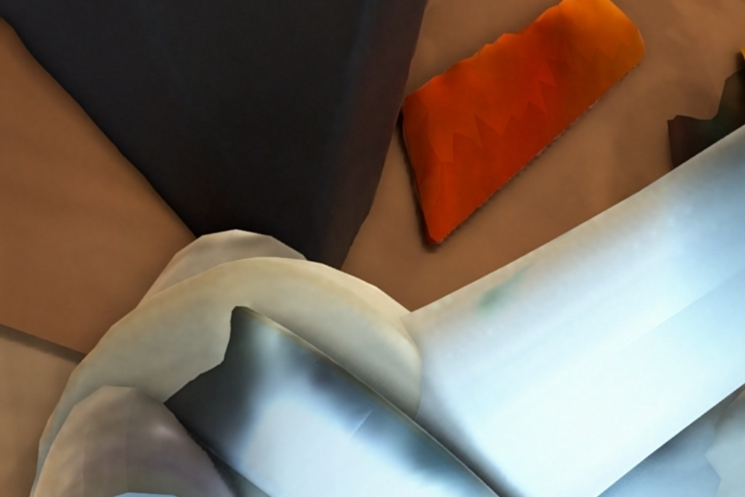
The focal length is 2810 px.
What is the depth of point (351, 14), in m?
0.552
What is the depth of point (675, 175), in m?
0.440
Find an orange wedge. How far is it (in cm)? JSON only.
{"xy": [550, 68], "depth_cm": 62.7}
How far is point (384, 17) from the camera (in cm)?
56.4
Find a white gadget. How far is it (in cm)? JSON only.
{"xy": [551, 407], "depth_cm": 43.7}
